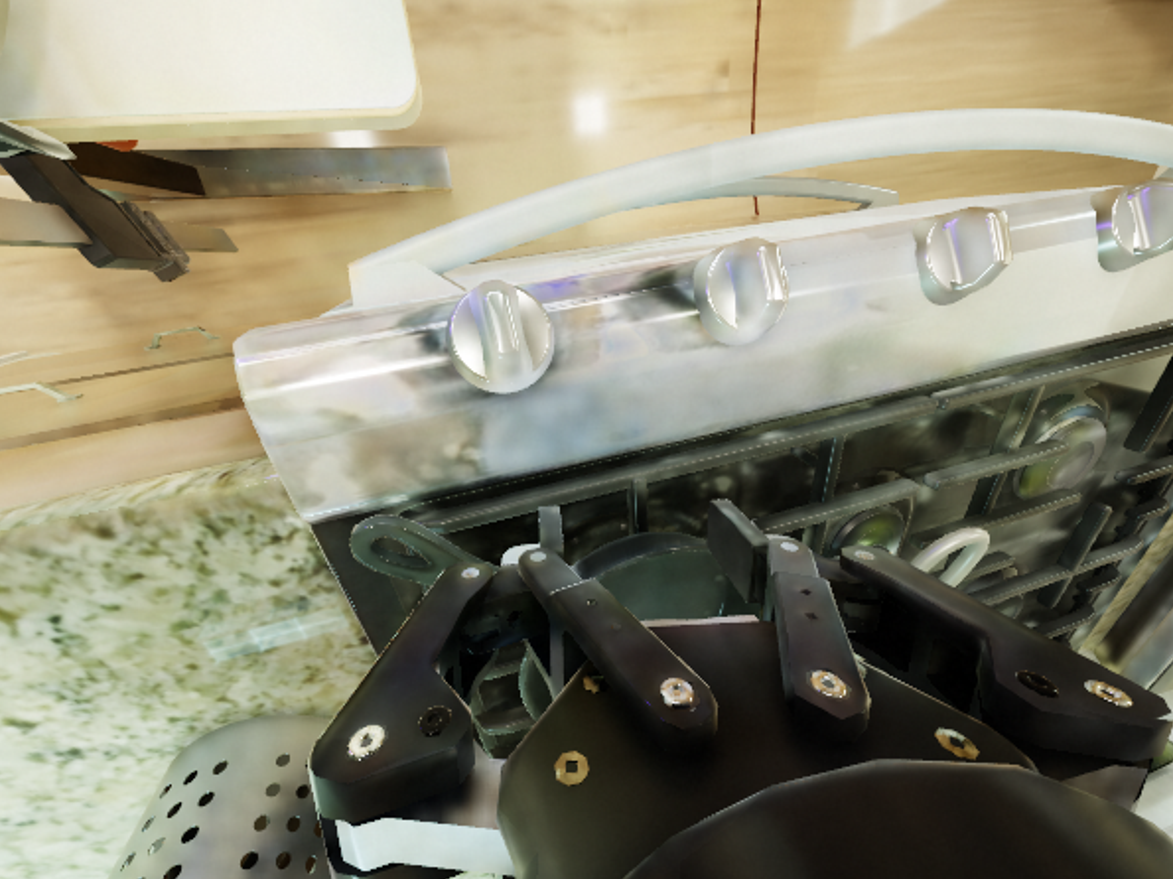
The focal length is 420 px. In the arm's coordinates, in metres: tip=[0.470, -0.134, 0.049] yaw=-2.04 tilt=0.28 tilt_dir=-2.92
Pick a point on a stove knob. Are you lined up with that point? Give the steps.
Stove knob: pixel (485, 351)
Spot straight below the gripper: (591, 453)
Gap right in the picture ≈ -0.051 m
Gap up in the picture ≈ 0.061 m
Picture right, in the arm's axes = (cos(yaw), sin(yaw)) = (cos(-2.04), sin(-2.04)) = (-0.452, -0.892)
Picture up, in the arm's axes = (-sin(yaw), cos(yaw)) = (0.892, -0.452)
Move = gap right × picture right + gap up × picture up = -0.051 × (-0.452, -0.892) + 0.061 × (0.892, -0.452) = (0.077, 0.018) m
Target = tip + move = (0.470, -0.134) + (0.077, 0.018) = (0.547, -0.116) m
Length of the move = √(0.077² + 0.018²) = 0.079 m
Lined up (within 0.02 m)? 0.079 ≥ 0.02, so no
